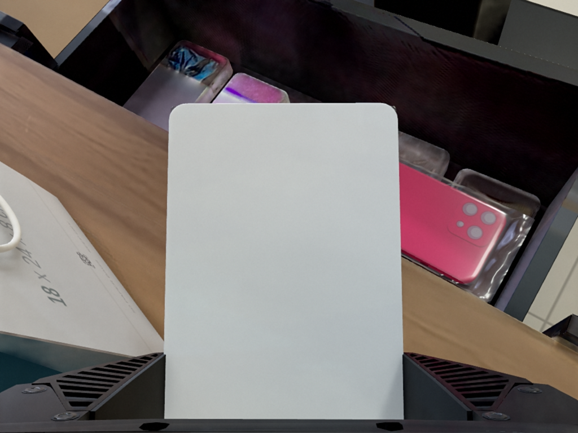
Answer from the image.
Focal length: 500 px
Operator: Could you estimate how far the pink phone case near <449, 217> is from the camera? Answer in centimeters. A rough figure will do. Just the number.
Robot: 47
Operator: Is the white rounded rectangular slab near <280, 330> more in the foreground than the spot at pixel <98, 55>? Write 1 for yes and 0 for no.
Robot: 1
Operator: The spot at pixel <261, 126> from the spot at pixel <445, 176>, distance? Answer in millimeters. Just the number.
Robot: 390
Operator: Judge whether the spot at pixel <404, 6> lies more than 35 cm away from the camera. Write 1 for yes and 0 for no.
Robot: 1
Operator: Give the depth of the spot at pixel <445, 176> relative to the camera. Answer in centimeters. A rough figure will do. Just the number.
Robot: 53
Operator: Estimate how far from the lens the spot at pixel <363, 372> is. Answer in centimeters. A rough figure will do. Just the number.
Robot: 17
